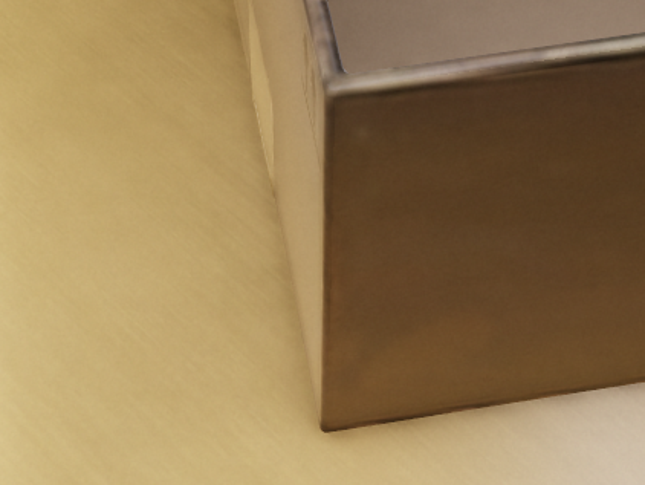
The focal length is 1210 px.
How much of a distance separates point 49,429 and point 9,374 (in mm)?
37

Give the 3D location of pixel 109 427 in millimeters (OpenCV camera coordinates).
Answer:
(-103, 90, 579)

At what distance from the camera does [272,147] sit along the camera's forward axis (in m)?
0.608

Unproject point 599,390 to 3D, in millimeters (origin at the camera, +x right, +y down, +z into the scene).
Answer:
(137, 73, 597)

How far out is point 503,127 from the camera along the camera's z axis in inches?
15.12

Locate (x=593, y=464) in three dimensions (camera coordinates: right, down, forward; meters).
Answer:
(0.130, 0.106, 0.577)

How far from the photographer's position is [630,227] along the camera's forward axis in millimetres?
457

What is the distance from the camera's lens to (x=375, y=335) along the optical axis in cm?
49.7

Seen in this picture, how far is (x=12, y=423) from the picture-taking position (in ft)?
1.899

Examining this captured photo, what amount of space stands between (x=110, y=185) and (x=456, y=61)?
33.2 centimetres

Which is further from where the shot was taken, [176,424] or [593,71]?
[176,424]

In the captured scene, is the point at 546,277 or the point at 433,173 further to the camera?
the point at 546,277

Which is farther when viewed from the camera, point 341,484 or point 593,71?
point 341,484

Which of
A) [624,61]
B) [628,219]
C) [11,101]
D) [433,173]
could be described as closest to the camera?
[624,61]

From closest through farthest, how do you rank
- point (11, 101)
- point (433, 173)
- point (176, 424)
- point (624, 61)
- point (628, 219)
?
point (624, 61) < point (433, 173) < point (628, 219) < point (176, 424) < point (11, 101)

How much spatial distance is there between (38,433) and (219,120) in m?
0.205

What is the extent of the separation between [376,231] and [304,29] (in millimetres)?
81

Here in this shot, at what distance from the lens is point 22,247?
0.630m

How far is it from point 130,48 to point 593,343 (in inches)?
12.69

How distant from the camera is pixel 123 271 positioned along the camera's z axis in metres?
0.624

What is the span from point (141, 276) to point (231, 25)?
175 millimetres

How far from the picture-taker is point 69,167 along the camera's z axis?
65.7 cm

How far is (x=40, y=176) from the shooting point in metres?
0.653
